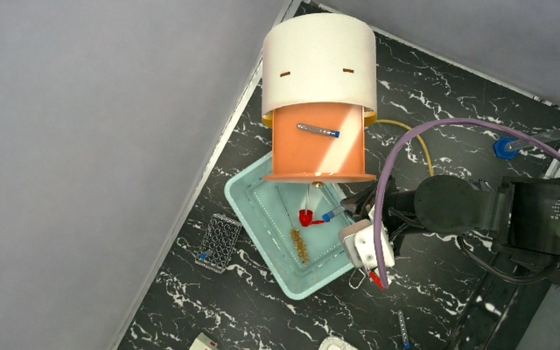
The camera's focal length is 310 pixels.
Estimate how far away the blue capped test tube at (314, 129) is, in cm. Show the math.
True size: about 7.6 cm
Edges: (296, 125), (335, 134)
Size in pixels = sqrt((335 - 296)^2 + (134 - 125)^2) = 40 px
Depth = focal length * true size / size in pixels = 310 * 7.6 / 40 = 58.9 cm
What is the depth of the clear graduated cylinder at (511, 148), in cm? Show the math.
True size: about 5.2 cm
Edges: (510, 160), (513, 138)
Size in pixels = sqrt((513 - 510)^2 + (160 - 138)^2) = 22 px
Depth = focal length * true size / size in pixels = 310 * 5.2 / 22 = 73.3 cm
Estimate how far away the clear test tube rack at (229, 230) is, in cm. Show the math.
True size: about 13.4 cm
Edges: (208, 268), (228, 217)
Size in pixels = sqrt((228 - 208)^2 + (268 - 217)^2) = 55 px
Depth = focal length * true size / size in pixels = 310 * 13.4 / 55 = 75.5 cm
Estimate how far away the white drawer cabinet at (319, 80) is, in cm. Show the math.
True size: about 31.6 cm
Edges: (319, 13), (319, 188)
Size in pixels = 188 - 13 = 175 px
Depth = focal length * true size / size in pixels = 310 * 31.6 / 175 = 56.0 cm
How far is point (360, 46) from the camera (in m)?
0.571
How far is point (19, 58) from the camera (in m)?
0.307
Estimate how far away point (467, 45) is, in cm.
68.9
